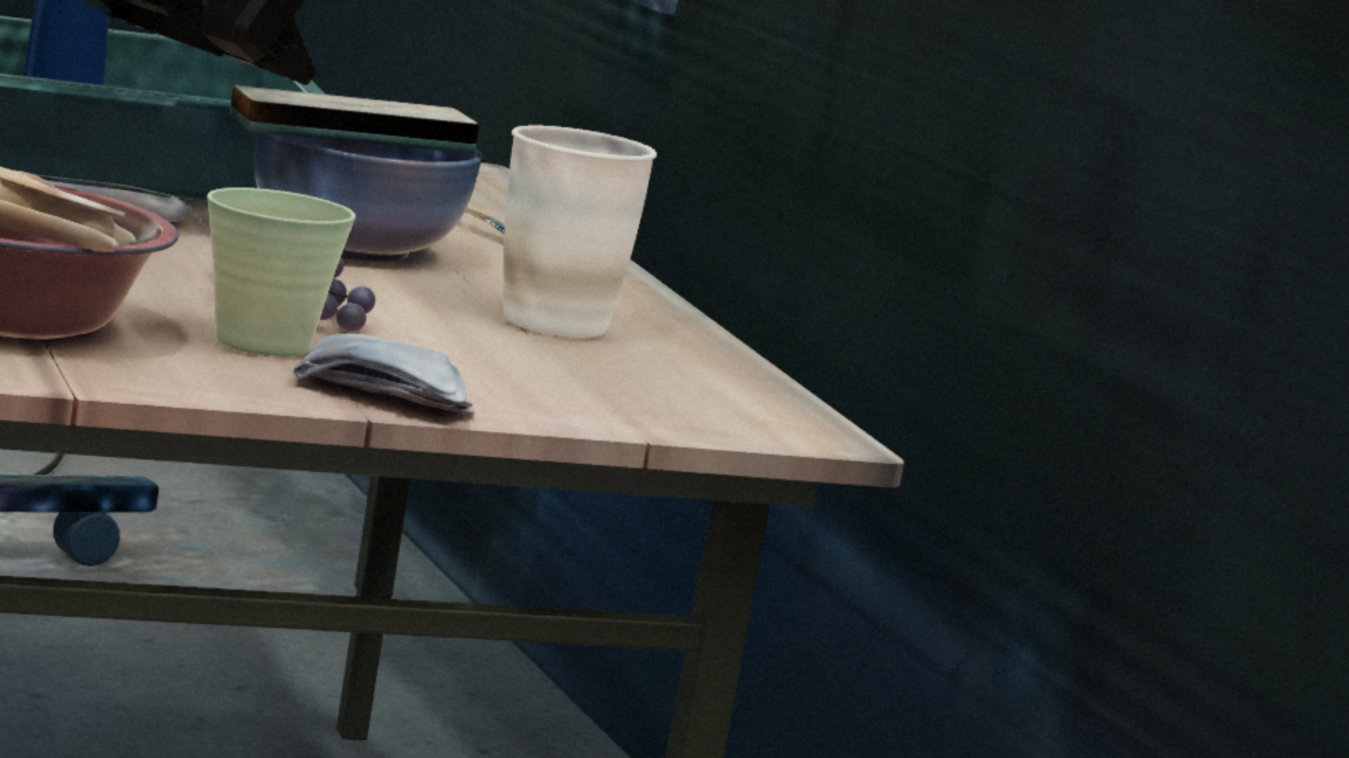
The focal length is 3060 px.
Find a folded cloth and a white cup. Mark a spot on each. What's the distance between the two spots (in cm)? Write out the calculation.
Folded cloth: pixel (416, 370), depth ~ 153.9 cm
White cup: pixel (552, 263), depth ~ 176.0 cm
Difference across the image ~ 10.2 cm
Depth difference = 176.0 - 153.9 = 22.1 cm
Straight-line distance = sqrt(difference across the image**2 + depth difference**2) = sqrt(10.2**2 + 22.1**2) = 24.3 cm
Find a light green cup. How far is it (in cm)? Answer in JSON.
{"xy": [272, 288], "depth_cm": 160.3}
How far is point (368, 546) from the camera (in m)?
2.326
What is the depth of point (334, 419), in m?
1.518
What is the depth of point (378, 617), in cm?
161.5
